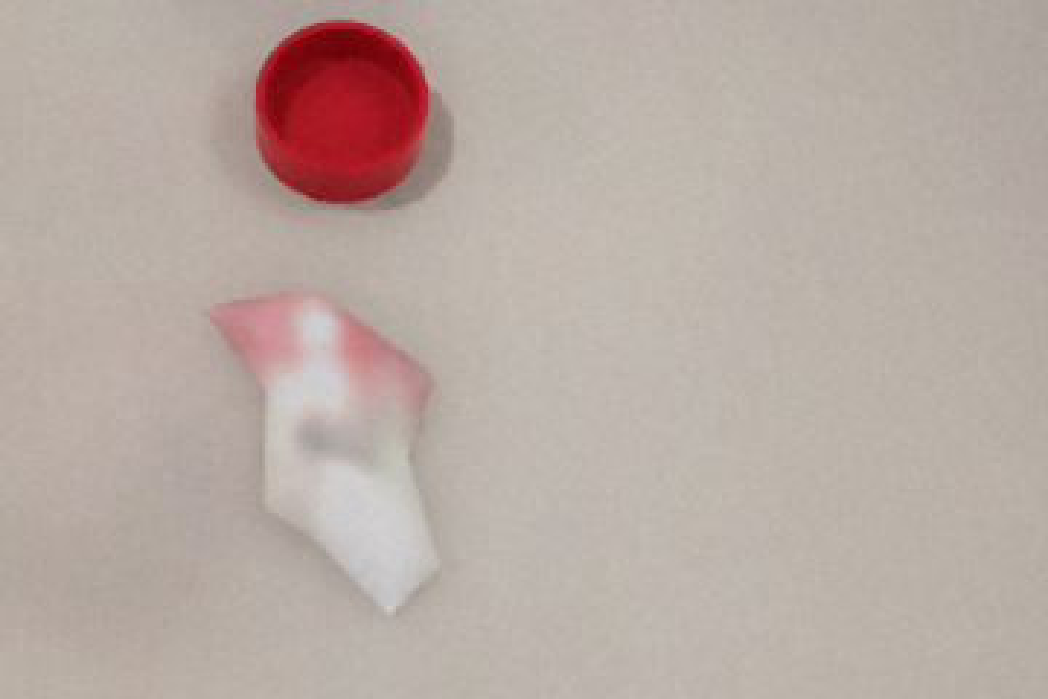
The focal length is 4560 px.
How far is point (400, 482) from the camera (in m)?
0.714
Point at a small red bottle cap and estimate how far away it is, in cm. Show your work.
Position in the image: (339, 100)
Edge pixels: (340, 21), (340, 203)
Size in pixels = 203 − 21 = 182 px
True size ≈ 3.0 cm
Depth = focal length × true size ÷ size in pixels = 4560 × 3.0 ÷ 182 = 75.2 cm
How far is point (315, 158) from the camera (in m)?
0.739
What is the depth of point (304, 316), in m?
0.724
